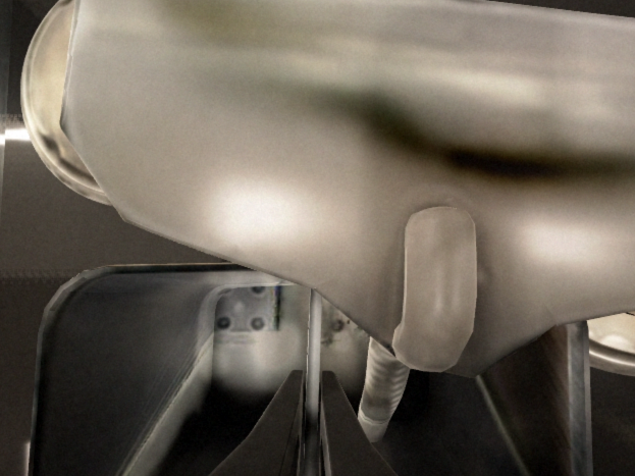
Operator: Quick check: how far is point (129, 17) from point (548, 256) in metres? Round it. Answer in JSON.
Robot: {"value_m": 0.09}
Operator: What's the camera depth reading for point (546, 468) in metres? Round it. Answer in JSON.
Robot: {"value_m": 0.10}
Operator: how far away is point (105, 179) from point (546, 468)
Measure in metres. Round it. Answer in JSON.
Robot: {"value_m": 0.12}
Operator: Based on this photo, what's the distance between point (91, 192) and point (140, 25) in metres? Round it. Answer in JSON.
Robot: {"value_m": 0.16}
